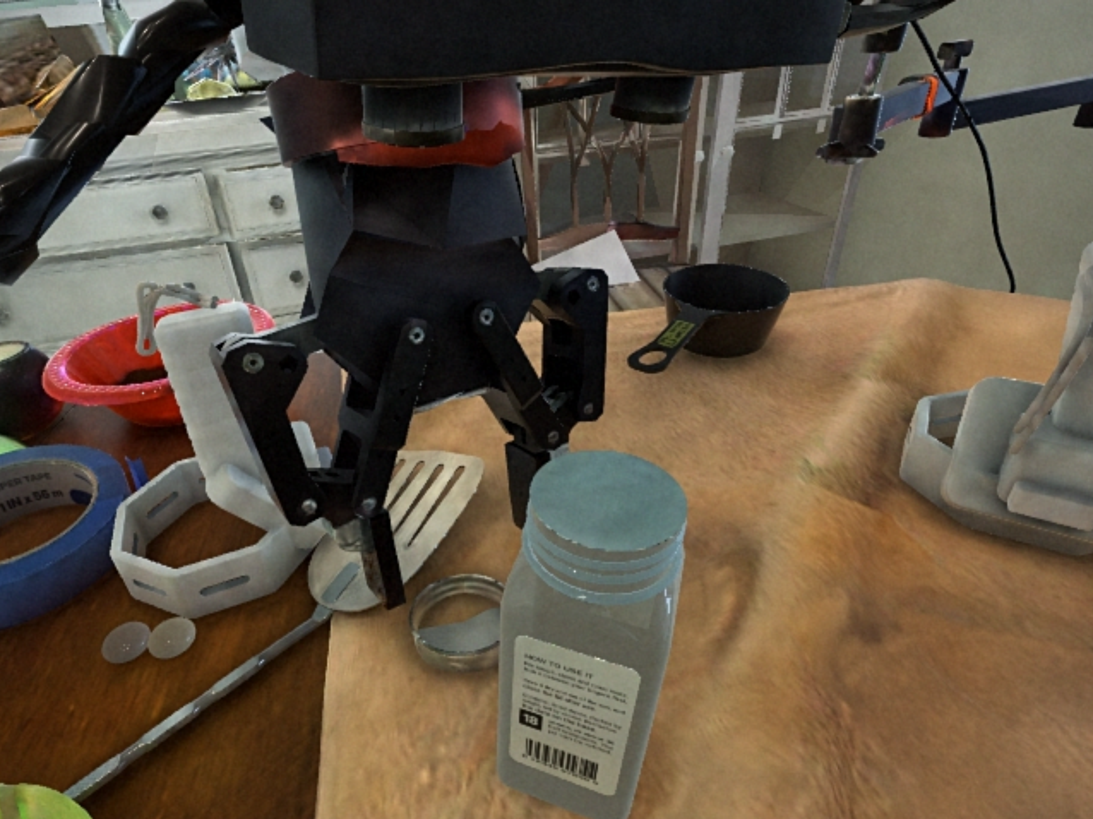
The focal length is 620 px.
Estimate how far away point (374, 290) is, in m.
0.189
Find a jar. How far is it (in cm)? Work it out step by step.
Location: (561, 669)
Edge pixels: (500, 610), (669, 651)
Span in pixels = sqrt((669 - 500)^2 + (651 - 610)^2) = 174 px
Real span ≈ 4.1 cm
Depth = focal length * real span / span in pixels = 620 * 4.1 / 174 = 14.6 cm
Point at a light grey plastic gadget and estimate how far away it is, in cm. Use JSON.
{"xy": [225, 480], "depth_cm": 26.5}
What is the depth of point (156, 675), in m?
0.254
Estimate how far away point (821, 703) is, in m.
0.206
